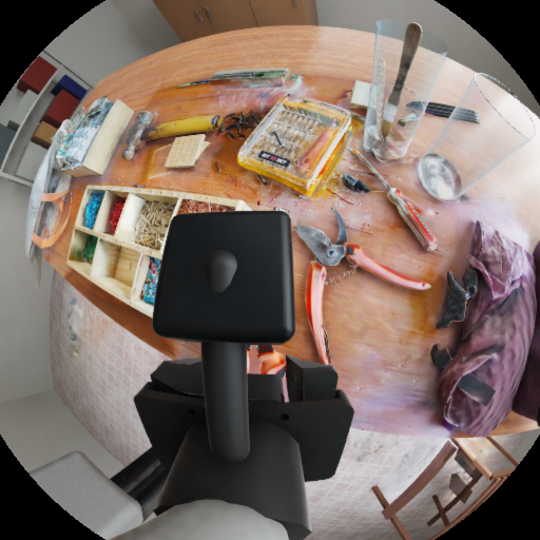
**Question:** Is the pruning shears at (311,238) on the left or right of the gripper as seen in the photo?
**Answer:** Right

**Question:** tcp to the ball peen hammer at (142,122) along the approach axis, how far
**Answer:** 136 millimeters

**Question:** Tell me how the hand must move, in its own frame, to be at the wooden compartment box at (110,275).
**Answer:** 225 millimeters to the left, 64 millimeters up and 91 millimeters forward

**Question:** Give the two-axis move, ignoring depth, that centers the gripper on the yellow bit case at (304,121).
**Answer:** 55 millimeters to the right and 252 millimeters up

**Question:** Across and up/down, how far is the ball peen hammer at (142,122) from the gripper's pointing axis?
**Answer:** 218 millimeters to the left and 338 millimeters up

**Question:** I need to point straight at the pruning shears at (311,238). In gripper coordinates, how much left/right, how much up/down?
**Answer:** 57 millimeters to the right and 108 millimeters up

